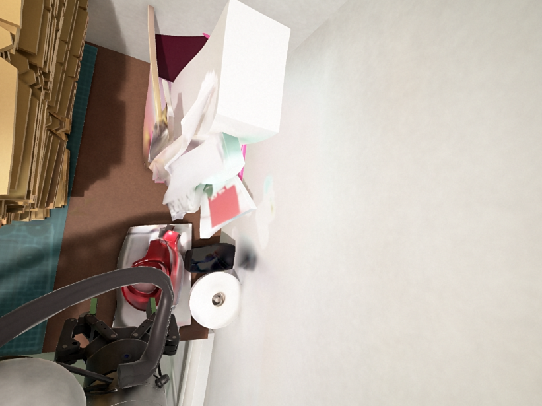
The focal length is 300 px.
1. Find the distance between the spot at pixel column 29, row 121 and the camera. Reply in plain English.
The depth is 326 mm.
2. Can you tell how far the white rectangular block at column 250, row 47 is from the camera? Reply in plain English.
About 441 mm from the camera.
3. Looking at this photo, would you say the small black case at column 225, row 251 is nearer to the camera than the spot at pixel column 251, row 80? Yes or no?
No
4. What's the camera depth reading for the spot at pixel column 260, row 48? Reply in plain English.
448 mm.
5. What's the difference between how far the spot at pixel column 166, row 271 is and how far the spot at pixel column 29, row 149 is from the camera? Reply in plain English.
Around 273 mm deeper.
